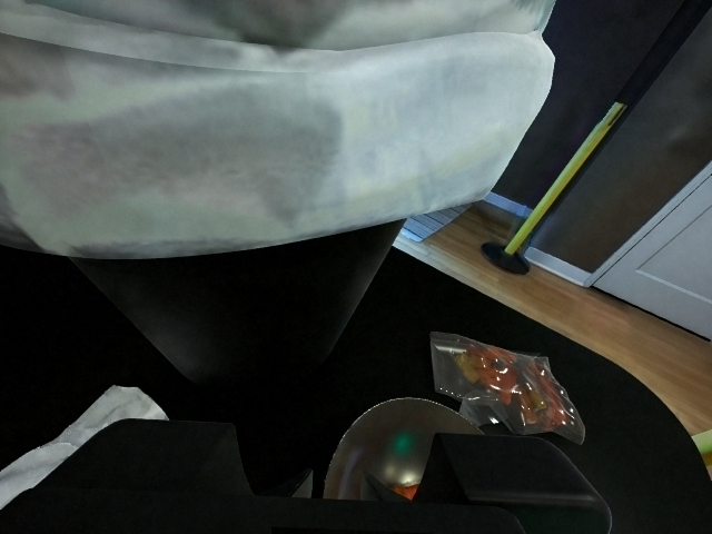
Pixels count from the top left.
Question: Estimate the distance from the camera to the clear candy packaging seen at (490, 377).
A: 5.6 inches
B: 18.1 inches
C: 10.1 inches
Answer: C

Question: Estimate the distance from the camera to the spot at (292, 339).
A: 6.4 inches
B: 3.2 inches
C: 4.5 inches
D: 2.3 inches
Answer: A

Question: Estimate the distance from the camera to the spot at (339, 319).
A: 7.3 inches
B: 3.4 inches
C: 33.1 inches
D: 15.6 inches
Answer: A

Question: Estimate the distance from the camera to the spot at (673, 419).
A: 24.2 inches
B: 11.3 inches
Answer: B

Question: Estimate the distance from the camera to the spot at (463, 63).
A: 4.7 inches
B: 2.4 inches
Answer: B

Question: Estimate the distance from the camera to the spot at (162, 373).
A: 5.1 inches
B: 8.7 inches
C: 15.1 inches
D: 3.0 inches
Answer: B

